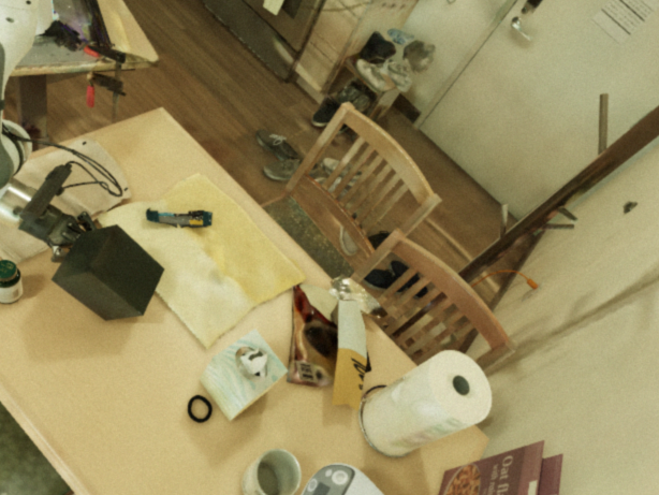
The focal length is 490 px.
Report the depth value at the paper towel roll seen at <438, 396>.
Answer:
~3.1 feet
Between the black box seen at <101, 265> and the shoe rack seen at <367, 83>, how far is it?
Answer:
~6.8 feet
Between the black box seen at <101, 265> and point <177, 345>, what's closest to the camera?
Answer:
The black box seen at <101, 265>
